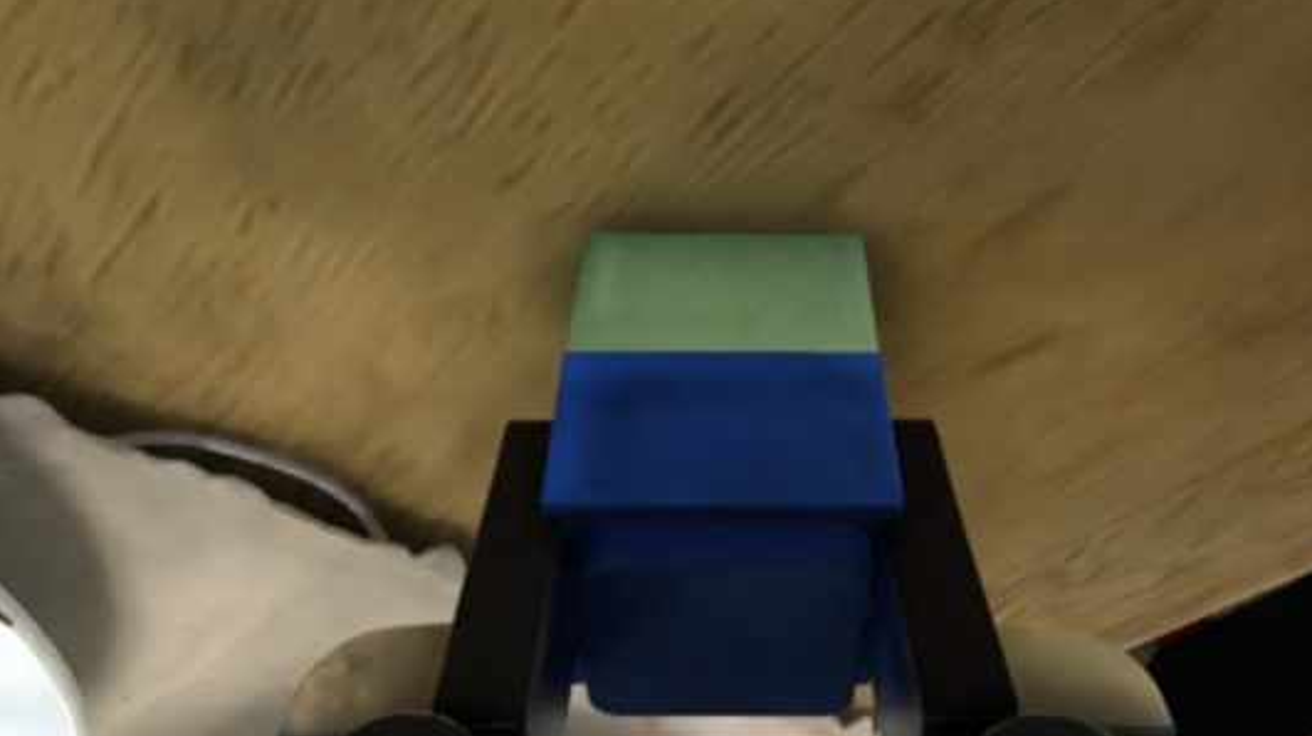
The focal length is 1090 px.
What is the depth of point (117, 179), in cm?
12.0
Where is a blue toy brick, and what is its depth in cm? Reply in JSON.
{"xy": [673, 606], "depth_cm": 9.8}
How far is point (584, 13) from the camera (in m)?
0.11
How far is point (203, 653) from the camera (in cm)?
18.2
